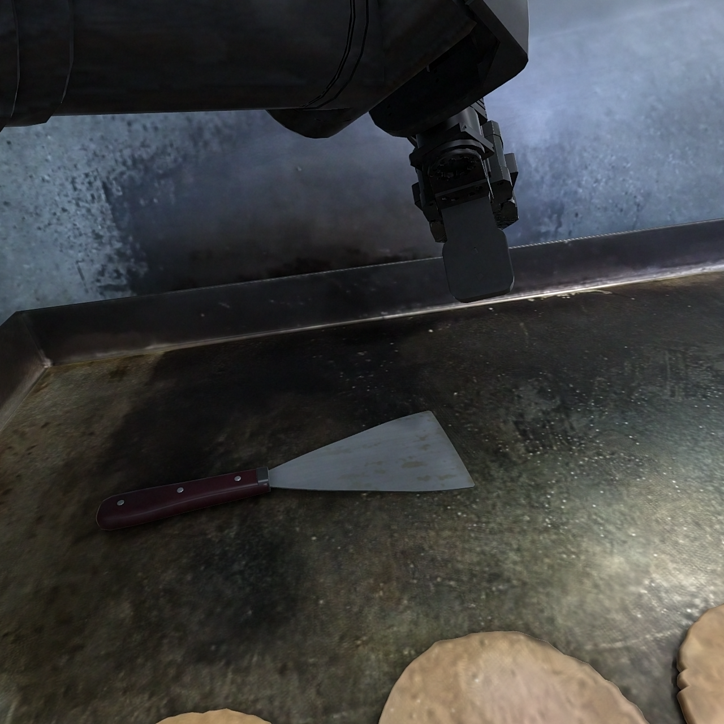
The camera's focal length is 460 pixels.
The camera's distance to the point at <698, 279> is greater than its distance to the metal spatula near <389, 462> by twenty-three centimetres.
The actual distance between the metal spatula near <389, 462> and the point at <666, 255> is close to forty-six centimetres.
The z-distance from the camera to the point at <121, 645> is twenty-three centimetres.
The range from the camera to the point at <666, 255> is fifty-five centimetres.
